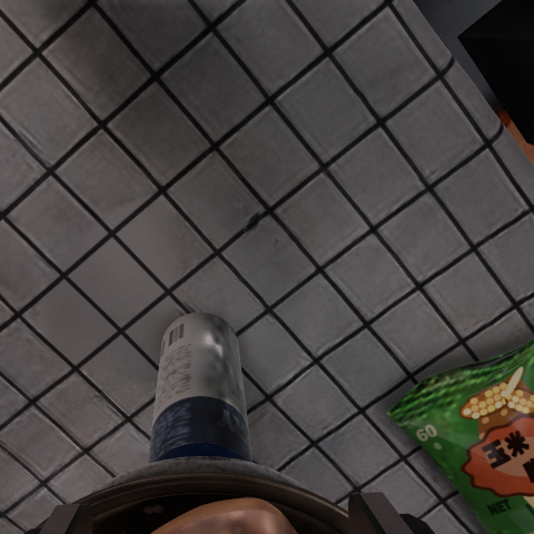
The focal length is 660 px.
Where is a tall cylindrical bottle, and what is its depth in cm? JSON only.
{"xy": [189, 396], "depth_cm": 30.2}
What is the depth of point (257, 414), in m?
0.417
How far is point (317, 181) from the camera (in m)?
0.364
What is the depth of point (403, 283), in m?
0.387
